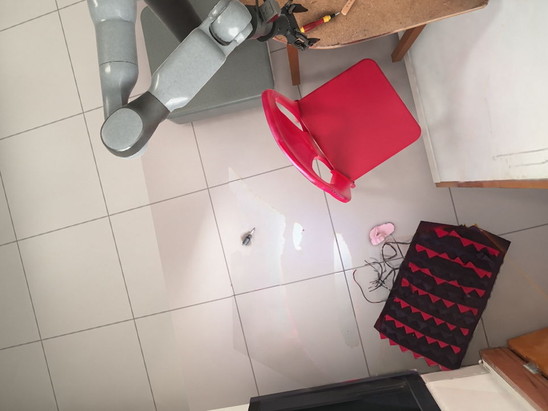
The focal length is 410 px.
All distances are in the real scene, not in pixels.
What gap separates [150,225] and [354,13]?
157.0 centimetres

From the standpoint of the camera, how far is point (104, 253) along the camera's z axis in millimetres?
2307

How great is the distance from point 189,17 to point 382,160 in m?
0.94

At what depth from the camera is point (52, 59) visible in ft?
7.52

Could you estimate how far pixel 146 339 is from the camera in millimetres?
2303

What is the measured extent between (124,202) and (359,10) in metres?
1.64

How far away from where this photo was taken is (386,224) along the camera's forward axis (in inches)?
84.92

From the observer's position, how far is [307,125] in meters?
1.75

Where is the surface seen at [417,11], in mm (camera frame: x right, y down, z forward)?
(399, -541, 1179)

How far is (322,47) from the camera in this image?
1.21 metres

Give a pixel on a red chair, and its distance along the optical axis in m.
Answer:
(332, 114), 1.734 m

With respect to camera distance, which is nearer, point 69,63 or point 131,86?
point 131,86

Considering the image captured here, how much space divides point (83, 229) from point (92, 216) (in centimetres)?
9.8

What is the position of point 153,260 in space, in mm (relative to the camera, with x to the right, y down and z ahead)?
(-678, 308, 2283)

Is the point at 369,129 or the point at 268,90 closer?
the point at 268,90

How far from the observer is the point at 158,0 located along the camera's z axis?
1.31m

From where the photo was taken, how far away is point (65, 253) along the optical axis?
2327 mm

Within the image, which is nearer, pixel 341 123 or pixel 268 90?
pixel 268 90
